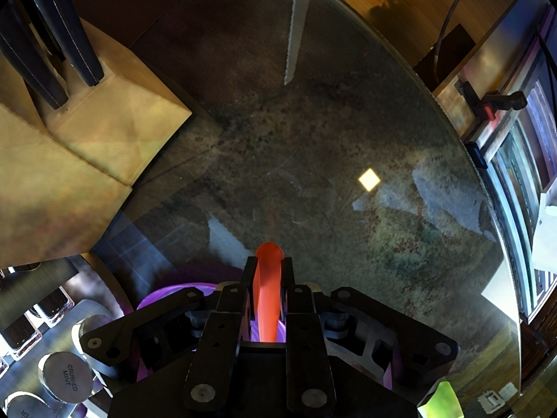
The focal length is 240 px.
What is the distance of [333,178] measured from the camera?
194mm

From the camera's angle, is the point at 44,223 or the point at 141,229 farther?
the point at 141,229

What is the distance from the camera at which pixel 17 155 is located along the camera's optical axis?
0.048 meters

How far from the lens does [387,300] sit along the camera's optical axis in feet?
0.724

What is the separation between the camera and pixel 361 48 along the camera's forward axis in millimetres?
170

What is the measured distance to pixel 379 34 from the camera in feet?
0.549

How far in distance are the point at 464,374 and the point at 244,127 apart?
21.42 inches

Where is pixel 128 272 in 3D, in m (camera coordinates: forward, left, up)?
(0.213, 0.162, -0.069)

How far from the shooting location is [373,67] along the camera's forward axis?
6.83 inches

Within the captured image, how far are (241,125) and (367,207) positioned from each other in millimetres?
130

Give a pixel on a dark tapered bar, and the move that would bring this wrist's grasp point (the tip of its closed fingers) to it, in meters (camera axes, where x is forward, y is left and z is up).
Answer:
(85, 62), offset (-0.089, 0.068, 0.095)

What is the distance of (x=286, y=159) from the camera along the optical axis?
7.52 inches

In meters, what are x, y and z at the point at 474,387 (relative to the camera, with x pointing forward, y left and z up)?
(0.287, -0.446, -0.406)

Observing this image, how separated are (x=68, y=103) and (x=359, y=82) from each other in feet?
0.677

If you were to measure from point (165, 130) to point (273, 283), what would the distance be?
138mm

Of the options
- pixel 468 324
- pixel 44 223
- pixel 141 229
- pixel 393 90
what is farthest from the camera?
pixel 468 324

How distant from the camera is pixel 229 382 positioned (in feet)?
0.152

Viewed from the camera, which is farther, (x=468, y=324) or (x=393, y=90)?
(x=468, y=324)
